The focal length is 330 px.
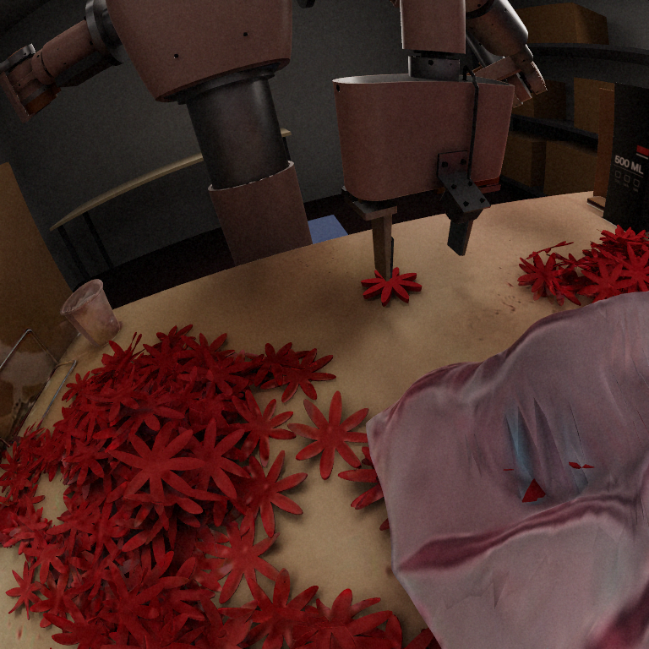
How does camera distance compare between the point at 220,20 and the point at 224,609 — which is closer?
the point at 224,609

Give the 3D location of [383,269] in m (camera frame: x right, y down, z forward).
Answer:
(0.051, -0.048, 0.281)

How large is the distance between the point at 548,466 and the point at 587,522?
0.037 m

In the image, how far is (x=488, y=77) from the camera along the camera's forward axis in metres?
0.311

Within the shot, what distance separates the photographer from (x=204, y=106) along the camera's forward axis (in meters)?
0.438

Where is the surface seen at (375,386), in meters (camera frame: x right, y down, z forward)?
(0.040, 0.048, 0.249)

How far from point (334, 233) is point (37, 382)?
1.030 m

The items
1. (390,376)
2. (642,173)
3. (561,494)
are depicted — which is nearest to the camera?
(561,494)

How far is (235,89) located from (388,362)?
1.591 feet

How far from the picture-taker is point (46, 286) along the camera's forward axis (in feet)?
1.172

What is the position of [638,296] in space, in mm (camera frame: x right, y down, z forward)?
(113, -10, 80)

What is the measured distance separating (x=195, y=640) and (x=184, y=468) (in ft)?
0.361

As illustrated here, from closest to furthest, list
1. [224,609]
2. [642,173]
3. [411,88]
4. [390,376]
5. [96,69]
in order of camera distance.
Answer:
[224,609]
[411,88]
[390,376]
[642,173]
[96,69]

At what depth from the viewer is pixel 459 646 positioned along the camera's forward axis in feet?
0.223

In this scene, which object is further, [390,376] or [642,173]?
[642,173]

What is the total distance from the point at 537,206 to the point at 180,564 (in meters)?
0.646

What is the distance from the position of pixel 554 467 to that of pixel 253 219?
57.1 cm

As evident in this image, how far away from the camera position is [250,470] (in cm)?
20.9

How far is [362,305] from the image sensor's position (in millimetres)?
330

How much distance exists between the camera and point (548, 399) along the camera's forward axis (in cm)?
10.2

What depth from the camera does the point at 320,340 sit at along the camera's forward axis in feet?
0.989

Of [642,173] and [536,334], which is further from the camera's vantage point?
[642,173]

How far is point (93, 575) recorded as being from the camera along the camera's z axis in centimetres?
14.4
